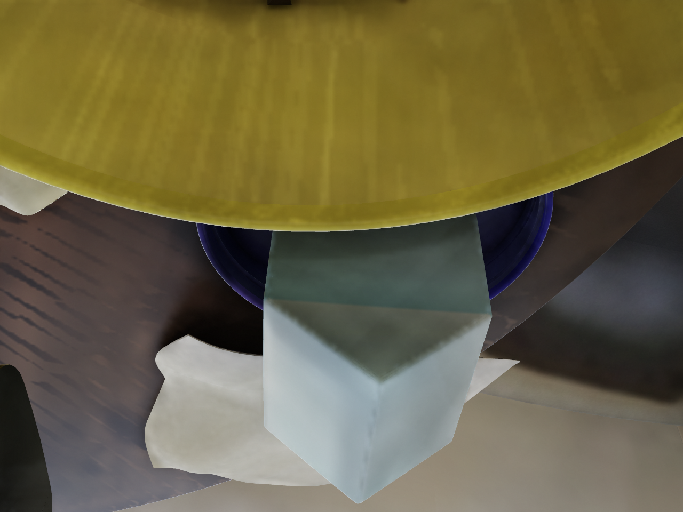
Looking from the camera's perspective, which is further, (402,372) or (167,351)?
(167,351)

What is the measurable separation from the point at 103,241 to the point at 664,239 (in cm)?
67.1

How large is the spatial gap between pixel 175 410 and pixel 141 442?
0.037 m

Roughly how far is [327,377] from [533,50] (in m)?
0.074

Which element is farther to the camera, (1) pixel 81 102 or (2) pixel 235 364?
(2) pixel 235 364

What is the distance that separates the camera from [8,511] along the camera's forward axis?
6.7cm

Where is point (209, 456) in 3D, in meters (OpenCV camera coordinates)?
(-0.053, 0.080, 0.290)

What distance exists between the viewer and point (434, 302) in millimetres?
152

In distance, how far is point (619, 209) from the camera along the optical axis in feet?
0.672

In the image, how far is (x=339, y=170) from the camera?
123mm

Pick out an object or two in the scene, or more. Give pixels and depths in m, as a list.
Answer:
- light blue block (382, 311): 0.149 m

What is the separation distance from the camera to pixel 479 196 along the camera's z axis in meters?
0.117

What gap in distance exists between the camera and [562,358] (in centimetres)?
79.6

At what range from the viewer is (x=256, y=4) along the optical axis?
134 millimetres

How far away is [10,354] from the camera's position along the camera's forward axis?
0.258 metres

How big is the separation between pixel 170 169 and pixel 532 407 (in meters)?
1.107

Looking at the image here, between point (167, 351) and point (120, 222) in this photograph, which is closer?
point (120, 222)

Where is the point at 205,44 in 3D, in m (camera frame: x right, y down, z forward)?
(-0.024, -0.038, 0.129)
